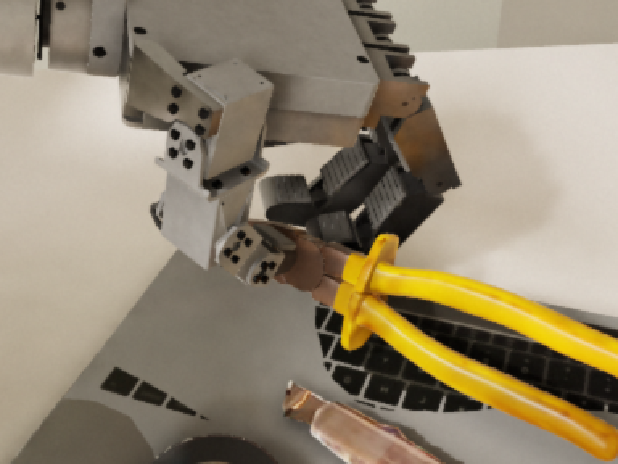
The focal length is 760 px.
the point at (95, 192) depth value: 54.2 cm
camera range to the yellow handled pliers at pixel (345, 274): 36.3 cm
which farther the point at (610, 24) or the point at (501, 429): the point at (610, 24)
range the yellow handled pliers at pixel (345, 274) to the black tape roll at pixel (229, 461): 10.2 cm
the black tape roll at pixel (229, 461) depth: 32.1 cm
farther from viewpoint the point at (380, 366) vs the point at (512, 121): the point at (512, 121)
